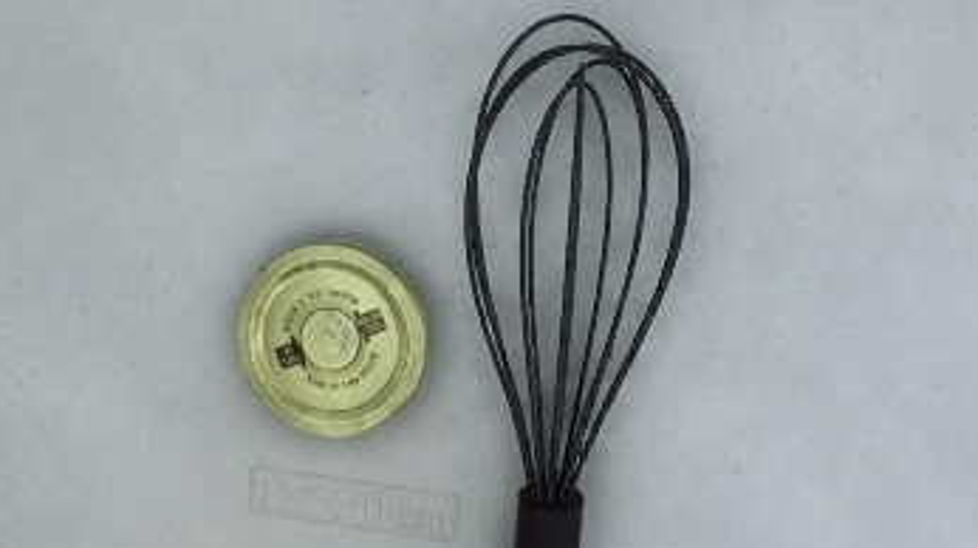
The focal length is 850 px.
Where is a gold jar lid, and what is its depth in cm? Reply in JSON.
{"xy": [351, 334], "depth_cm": 27.9}
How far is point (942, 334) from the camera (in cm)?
26.6
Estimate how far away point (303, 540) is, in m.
0.301
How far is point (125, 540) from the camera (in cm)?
30.9
